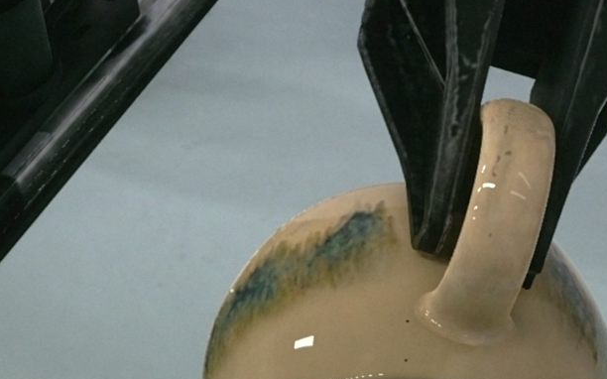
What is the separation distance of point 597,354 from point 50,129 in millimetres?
599

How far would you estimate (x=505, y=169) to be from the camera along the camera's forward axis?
439 millimetres

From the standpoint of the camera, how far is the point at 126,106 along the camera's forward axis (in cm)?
108.1

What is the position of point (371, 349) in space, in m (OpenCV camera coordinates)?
(0.015, 0.036, 0.451)

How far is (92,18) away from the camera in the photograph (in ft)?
3.598

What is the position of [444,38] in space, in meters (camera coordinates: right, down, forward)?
(0.034, -0.037, 0.487)

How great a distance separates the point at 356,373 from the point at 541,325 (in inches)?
1.84

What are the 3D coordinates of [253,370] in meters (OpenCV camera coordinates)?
(-0.012, 0.042, 0.465)

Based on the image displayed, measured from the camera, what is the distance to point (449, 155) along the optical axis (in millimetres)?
458

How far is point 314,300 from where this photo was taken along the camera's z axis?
46.4cm

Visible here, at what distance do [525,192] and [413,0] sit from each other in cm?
7.6

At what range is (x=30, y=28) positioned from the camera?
1.018 m

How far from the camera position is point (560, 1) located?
50.4 centimetres

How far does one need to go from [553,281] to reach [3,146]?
1.886 ft

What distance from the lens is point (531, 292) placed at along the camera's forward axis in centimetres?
46.9

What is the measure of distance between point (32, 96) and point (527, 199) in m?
0.624

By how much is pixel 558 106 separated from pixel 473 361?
63mm

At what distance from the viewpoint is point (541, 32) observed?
0.515 metres
